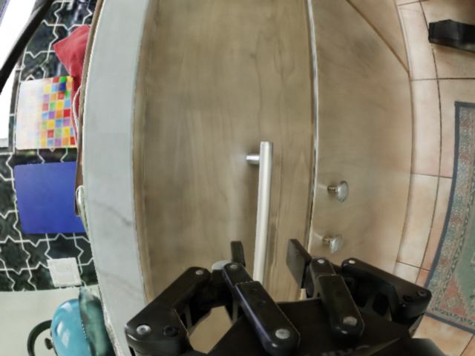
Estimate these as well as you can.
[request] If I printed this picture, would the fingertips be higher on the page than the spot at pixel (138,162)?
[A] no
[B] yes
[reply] A
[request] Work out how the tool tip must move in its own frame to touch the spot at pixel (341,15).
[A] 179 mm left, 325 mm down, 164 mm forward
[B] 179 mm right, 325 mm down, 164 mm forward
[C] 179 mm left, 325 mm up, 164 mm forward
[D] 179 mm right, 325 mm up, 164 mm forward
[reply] D
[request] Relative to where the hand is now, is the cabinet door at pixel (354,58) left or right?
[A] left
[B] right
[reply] B
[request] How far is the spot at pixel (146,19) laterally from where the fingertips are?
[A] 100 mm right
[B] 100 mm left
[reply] B
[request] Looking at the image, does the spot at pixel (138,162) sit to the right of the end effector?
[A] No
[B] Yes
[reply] A
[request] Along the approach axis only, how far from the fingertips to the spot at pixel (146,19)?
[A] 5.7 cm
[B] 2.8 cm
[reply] B
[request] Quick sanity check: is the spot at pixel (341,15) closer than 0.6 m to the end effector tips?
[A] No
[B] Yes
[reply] B
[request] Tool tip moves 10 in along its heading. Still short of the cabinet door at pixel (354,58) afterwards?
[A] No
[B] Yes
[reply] A
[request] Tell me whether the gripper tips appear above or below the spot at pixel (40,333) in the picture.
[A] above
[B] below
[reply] A
